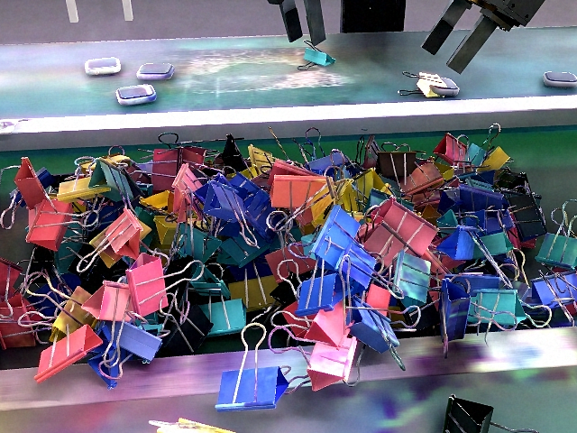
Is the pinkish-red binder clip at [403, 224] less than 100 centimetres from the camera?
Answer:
yes
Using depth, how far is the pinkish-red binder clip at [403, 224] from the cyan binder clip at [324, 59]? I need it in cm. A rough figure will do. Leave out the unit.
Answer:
52
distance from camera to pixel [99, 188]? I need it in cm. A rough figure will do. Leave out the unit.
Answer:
54
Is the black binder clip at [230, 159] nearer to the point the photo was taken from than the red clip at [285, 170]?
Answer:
no
